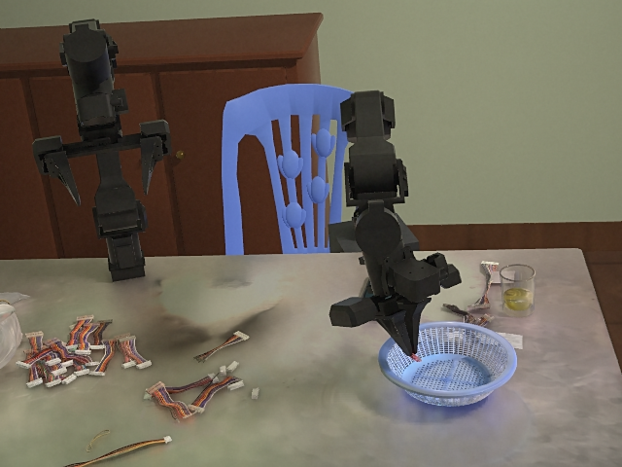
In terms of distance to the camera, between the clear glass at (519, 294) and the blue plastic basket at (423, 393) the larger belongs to the clear glass.
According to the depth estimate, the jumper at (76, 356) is 4.9 feet from the camera.
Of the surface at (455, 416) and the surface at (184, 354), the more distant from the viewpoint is the surface at (184, 354).
